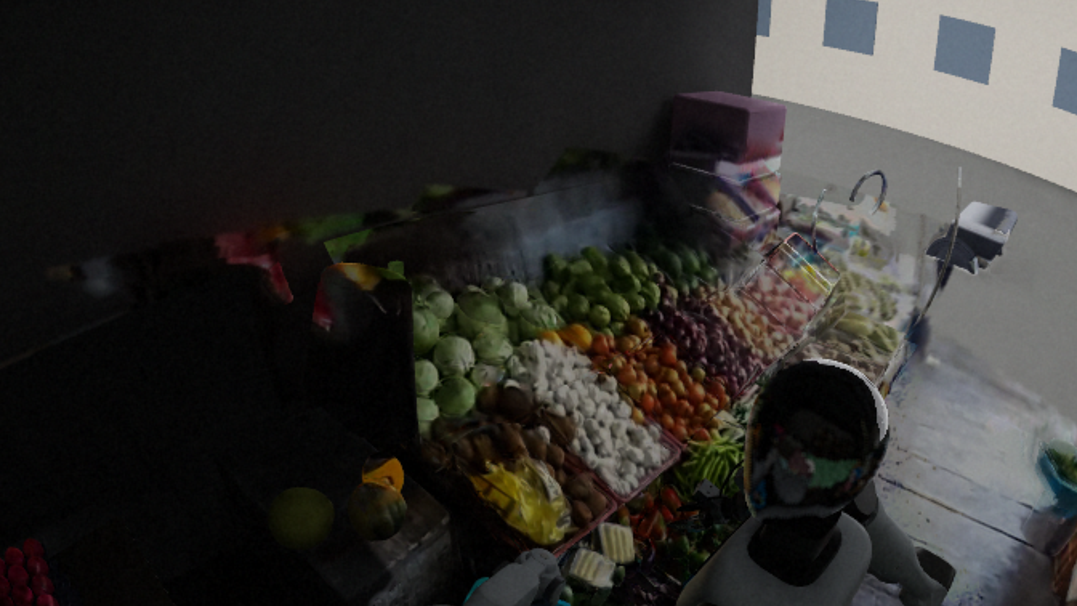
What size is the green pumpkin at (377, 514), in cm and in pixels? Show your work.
Actual span ≈ 13.7 cm
Endpoints: (377, 480), (377, 541)
Span in pixels = 541 - 480 = 61 px
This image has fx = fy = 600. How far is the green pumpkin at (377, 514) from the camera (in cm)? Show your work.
Depth = focal length · actual span / span in pixels = 600 · 13.7 / 61 = 134.8 cm
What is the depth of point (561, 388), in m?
1.69
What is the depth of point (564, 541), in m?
1.45
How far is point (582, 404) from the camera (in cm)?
169.6
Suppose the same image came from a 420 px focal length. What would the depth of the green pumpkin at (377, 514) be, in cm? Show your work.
Depth = focal length · actual span / span in pixels = 420 · 13.7 / 61 = 94.3 cm
